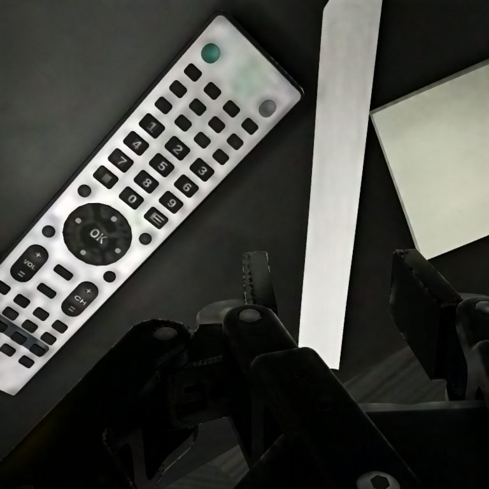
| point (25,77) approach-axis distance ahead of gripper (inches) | 4 |
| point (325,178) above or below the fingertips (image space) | above |
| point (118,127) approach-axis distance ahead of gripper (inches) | 3 |
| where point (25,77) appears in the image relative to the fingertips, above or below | above |
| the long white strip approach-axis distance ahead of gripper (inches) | 4 |
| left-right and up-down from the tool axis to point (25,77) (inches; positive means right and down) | -4, -2 |
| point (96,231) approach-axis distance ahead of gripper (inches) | 3 |
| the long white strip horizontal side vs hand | right |
